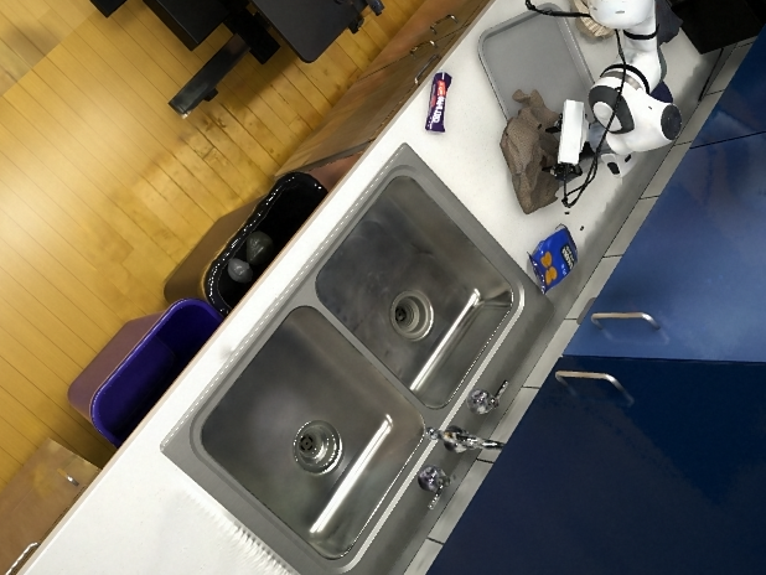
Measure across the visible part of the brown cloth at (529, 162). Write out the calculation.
Physical size ~ 28.0 cm
Opposite edges: (528, 95), (530, 212)
Size in pixels = sqrt((530 - 528)**2 + (212 - 95)**2) = 117 px
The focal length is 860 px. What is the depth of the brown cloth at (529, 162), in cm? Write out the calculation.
Depth = focal length * physical size / size in pixels = 860 * 28.0 / 117 = 205.8 cm
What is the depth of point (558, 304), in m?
2.039
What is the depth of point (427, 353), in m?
2.008
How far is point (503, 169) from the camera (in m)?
2.014
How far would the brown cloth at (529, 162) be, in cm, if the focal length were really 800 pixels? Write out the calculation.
Depth = focal length * physical size / size in pixels = 800 * 28.0 / 117 = 191.5 cm
